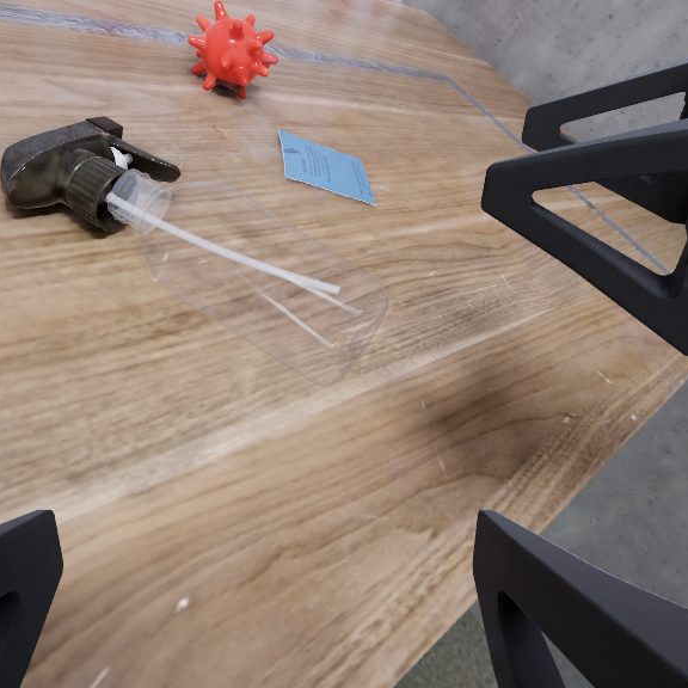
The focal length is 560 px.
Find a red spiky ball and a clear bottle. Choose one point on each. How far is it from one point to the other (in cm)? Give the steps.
Red spiky ball: pixel (243, 61), depth ≈ 43.1 cm
Clear bottle: pixel (293, 309), depth ≈ 24.8 cm
Difference in the image plane ≈ 20.8 cm
Depth difference = 43.1 - 24.8 = 18.3 cm
Straight-line distance = sqrt(difference in the image plane^2 + depth difference^2) = sqrt(20.8^2 + 18.3^2) = 27.7 cm
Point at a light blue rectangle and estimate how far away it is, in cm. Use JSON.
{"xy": [301, 165], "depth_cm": 42.8}
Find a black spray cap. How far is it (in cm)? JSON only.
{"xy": [41, 177], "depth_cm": 26.4}
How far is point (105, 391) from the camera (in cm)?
23.3
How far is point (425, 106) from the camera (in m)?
0.668
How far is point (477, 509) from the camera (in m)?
0.282
